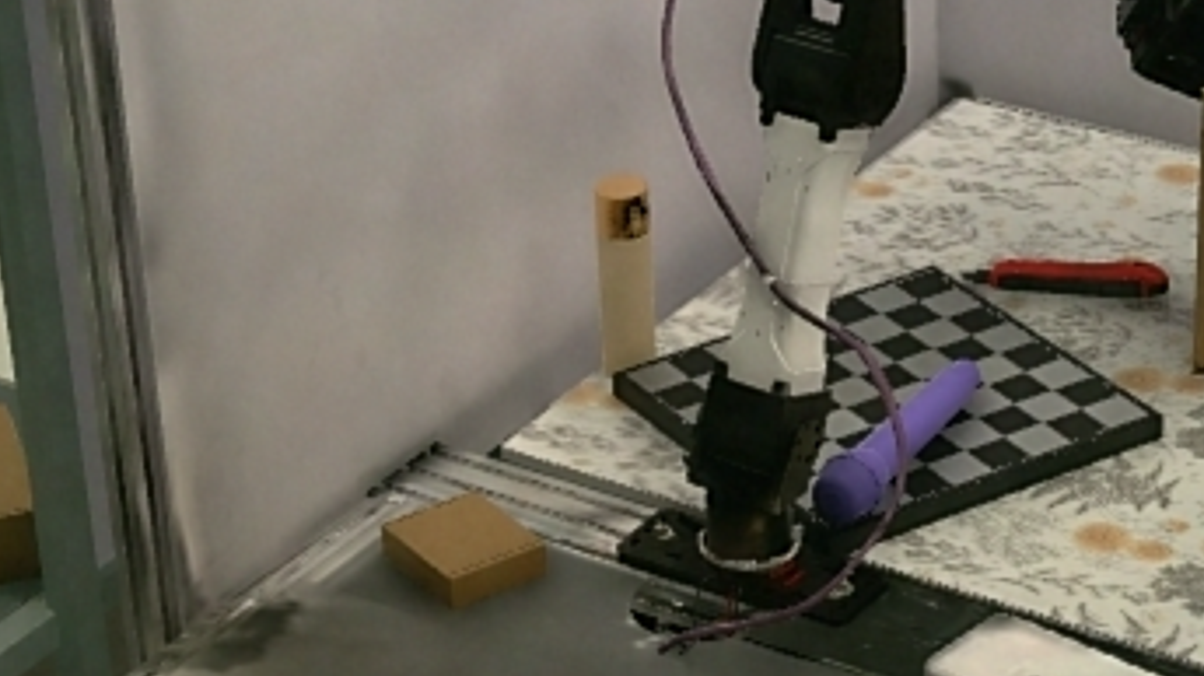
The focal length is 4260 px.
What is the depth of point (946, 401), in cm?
321.7
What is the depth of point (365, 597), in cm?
312.7
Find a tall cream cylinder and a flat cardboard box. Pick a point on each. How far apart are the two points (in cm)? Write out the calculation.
Tall cream cylinder: at (621, 302), depth ≈ 332.2 cm
Flat cardboard box: at (446, 565), depth ≈ 310.2 cm
Offset across the image ≈ 24.9 cm
Depth offset = 332.2 - 310.2 = 22.0 cm
Straight-line distance = √(offset across the image² + depth offset²) = √(24.9² + 22.0²) = 33.2 cm
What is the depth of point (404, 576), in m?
3.148
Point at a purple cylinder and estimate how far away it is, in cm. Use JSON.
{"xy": [845, 492], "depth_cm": 309.3}
